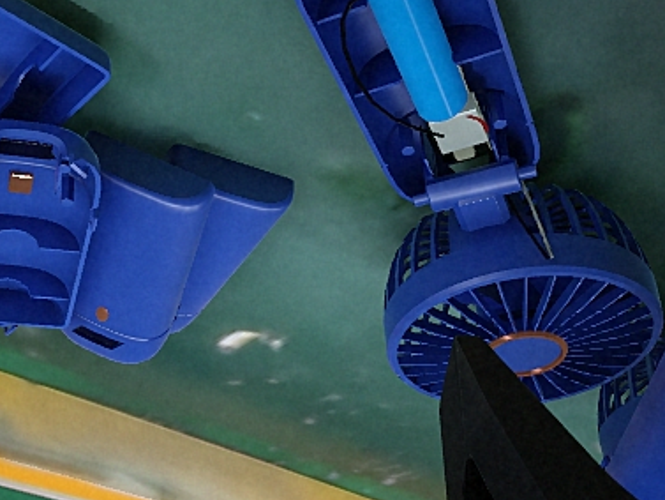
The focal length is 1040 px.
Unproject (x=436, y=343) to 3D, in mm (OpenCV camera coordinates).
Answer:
(32, 30, 332)

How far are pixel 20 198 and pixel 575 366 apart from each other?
0.19 metres

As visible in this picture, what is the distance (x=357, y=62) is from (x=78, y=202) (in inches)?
3.59

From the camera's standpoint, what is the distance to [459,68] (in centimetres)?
29.0

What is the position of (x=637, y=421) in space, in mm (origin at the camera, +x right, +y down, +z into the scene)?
(73, 41, 256)

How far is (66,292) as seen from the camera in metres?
0.34

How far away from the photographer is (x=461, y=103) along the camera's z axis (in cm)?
28.7

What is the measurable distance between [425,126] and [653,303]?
0.09 meters

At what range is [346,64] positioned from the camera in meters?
0.28

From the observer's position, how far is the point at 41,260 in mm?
333

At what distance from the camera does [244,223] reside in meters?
0.33

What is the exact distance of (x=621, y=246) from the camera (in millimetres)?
322

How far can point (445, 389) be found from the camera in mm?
133

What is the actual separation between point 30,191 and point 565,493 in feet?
0.78

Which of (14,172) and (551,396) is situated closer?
(14,172)
